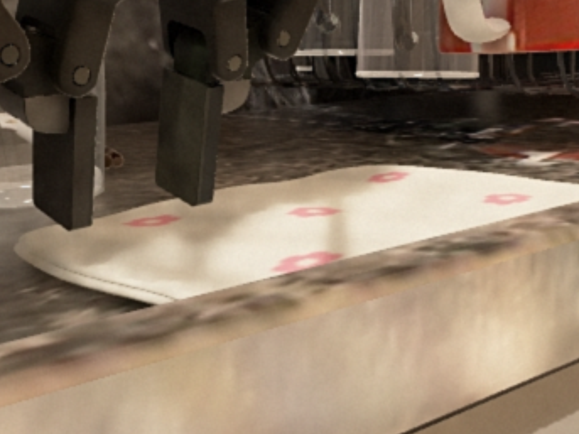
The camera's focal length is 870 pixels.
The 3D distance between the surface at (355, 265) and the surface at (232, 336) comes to 1.8 in.
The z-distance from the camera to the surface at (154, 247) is 10.6 in.
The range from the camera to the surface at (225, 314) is 6.6 in.
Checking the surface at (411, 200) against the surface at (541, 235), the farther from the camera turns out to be the surface at (411, 200).
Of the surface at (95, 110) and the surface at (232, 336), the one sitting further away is the surface at (95, 110).
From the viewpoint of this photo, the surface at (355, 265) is 7.7 in away.
